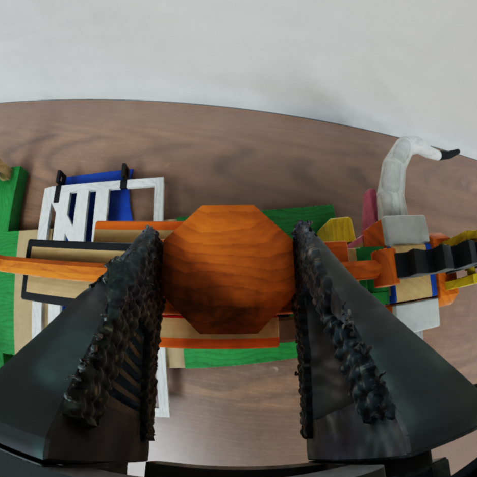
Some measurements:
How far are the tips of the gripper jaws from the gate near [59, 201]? 10.9 inches, roughly.
